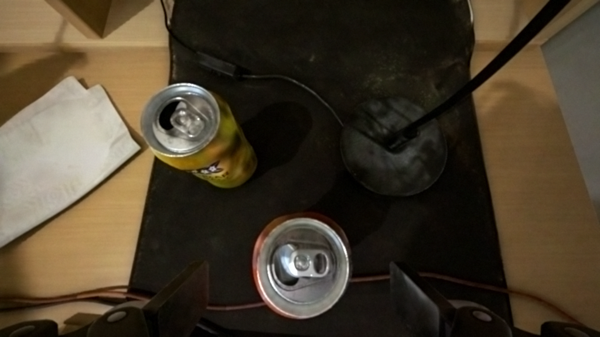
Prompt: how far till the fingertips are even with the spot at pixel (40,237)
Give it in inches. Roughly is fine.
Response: Around 5 in

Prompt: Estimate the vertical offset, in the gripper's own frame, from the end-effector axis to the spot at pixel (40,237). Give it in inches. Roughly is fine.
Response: Down: 1 in

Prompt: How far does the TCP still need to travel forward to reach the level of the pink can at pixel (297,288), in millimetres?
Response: Around 11 mm

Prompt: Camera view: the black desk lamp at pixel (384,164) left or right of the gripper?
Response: Right

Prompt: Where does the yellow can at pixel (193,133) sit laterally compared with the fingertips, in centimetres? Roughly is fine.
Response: Left: 7 cm

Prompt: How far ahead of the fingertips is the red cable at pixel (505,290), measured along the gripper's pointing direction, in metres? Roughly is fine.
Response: Around 0.11 m

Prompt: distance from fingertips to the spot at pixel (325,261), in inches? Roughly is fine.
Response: Around 1 in

